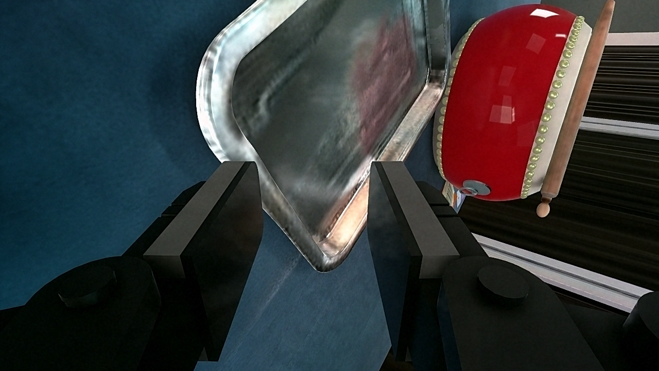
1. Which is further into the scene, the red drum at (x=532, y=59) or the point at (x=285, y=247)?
The red drum at (x=532, y=59), it's more distant.
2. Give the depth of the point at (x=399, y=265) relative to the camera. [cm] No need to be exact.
I'd estimate 5 cm.
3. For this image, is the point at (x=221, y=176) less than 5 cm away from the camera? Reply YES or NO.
NO
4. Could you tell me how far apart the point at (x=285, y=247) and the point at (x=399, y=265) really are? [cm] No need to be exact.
Best guess: 17 cm.
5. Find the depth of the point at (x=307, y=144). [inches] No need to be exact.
Looks like 8 in.
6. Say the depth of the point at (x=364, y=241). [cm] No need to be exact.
30 cm, roughly.
